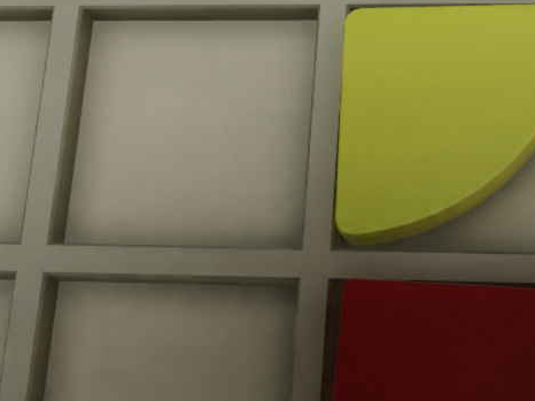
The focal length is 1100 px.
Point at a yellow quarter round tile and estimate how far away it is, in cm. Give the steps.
Pixel: (452, 68)
Edge pixels: (458, 5), (458, 216)
Size in the image = 216 − 5 = 211 px
Physical size ≈ 2.2 cm
Depth = focal length × physical size / size in the image = 1100 × 2.2 / 211 = 11.5 cm
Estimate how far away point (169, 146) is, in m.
0.12
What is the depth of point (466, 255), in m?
0.11
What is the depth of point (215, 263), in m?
0.11
